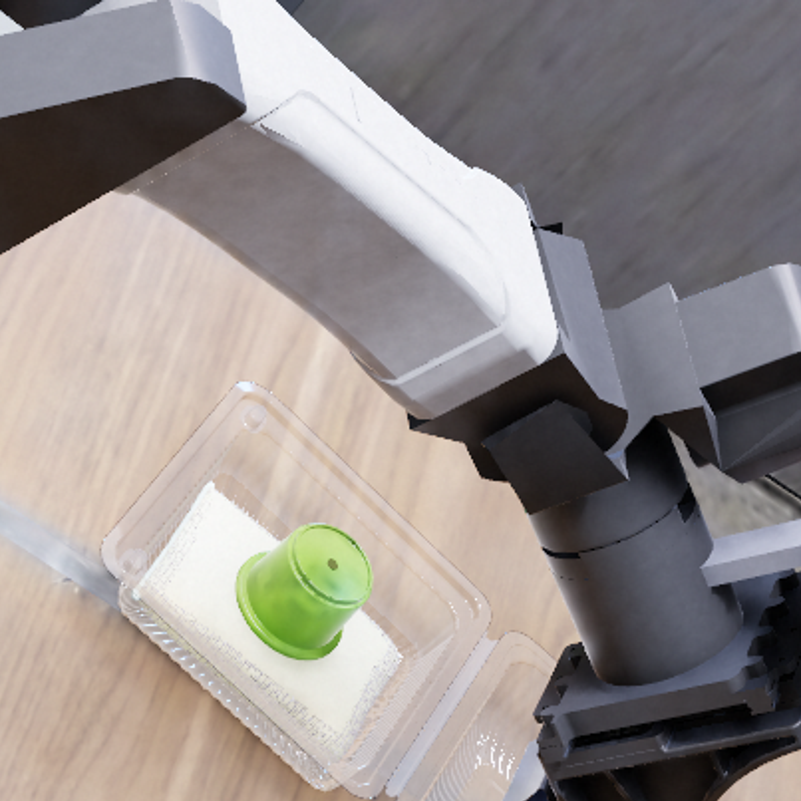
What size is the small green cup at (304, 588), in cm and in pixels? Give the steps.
Real size ≈ 5.5 cm
Edges: (256, 637), (353, 540)
Apparent size = √((353 − 256)² + (637 − 540)²) = 137 px
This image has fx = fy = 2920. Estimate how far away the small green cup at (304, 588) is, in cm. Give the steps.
Depth = focal length × real size / apparent size = 2920 × 5.5 / 137 = 117.2 cm
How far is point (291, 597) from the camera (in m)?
1.150
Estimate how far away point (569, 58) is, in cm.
262.6
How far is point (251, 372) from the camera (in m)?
1.269
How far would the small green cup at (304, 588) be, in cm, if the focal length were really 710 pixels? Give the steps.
Depth = focal length × real size / apparent size = 710 × 5.5 / 137 = 28.5 cm
